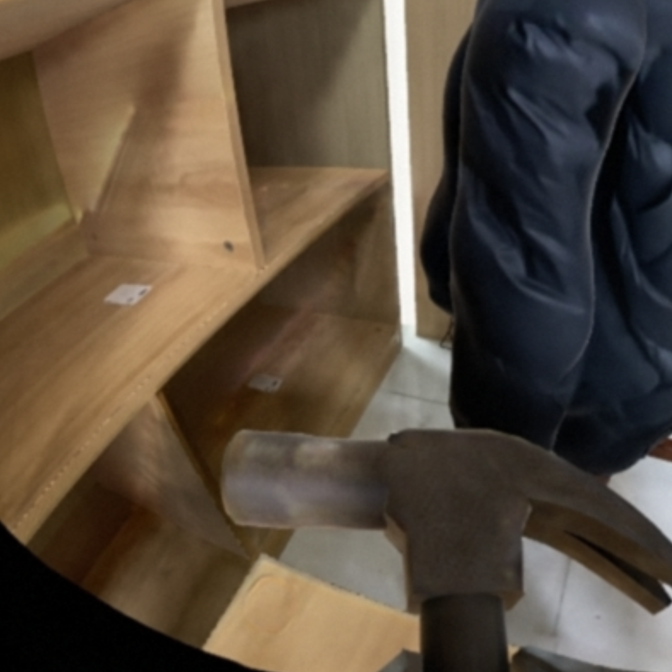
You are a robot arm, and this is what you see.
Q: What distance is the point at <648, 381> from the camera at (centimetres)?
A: 34.7
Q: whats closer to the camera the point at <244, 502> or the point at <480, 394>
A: point at <244, 502>
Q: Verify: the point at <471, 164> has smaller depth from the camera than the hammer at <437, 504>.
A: No
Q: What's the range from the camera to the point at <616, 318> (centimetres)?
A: 34.3
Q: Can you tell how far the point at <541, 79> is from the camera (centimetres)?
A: 22.2
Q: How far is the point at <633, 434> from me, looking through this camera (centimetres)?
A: 38.2
